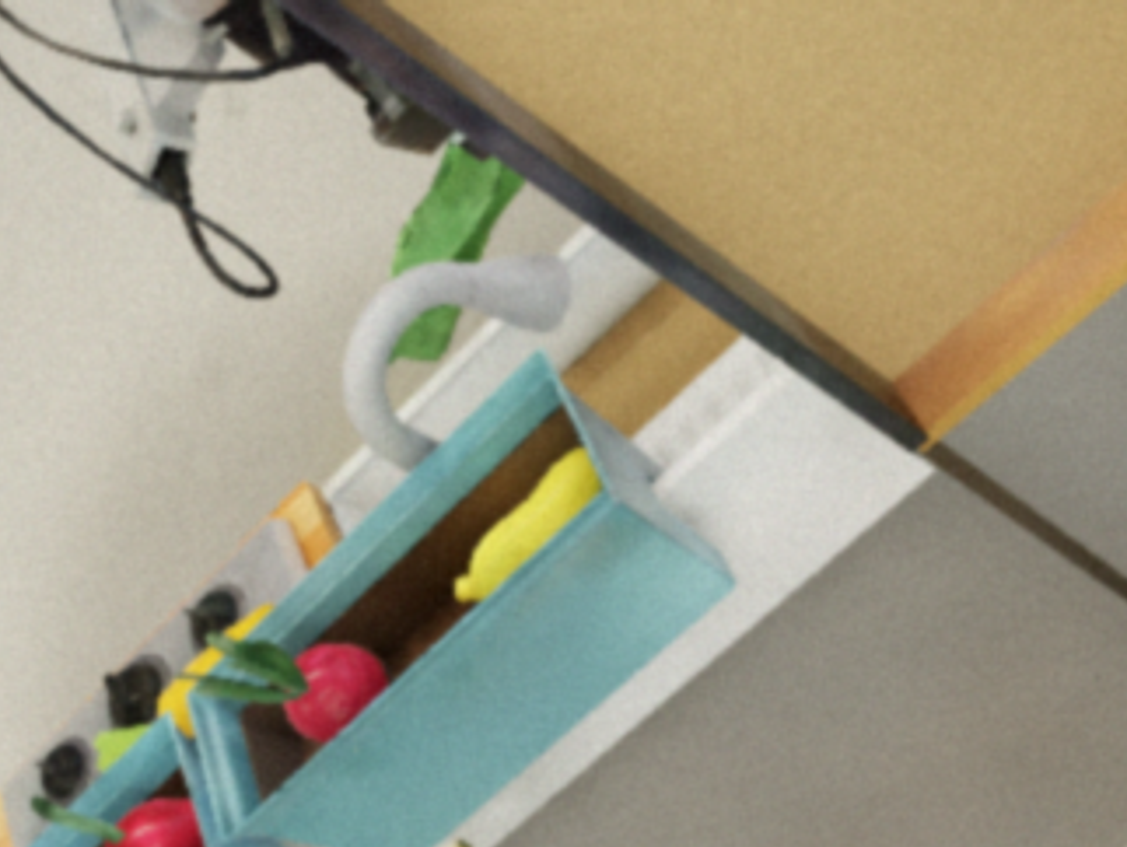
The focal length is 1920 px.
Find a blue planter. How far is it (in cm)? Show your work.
Position in the image: (624, 575)
Edge pixels: (257, 836), (649, 455)
Size in the image = sqrt((649 - 257)^2 + (836 - 455)^2) = 547 px
Real size: about 25.9 cm
Depth = focal length * real size / size in the image = 1920 * 25.9 / 547 = 90.9 cm
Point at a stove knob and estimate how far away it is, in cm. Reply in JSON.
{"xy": [127, 691], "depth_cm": 122.6}
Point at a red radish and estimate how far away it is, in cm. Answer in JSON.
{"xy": [309, 701], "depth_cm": 90.2}
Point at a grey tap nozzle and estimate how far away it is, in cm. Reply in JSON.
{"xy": [369, 407], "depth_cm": 88.2}
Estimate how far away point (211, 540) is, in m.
2.20
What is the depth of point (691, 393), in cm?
102.5
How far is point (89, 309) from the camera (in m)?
2.50
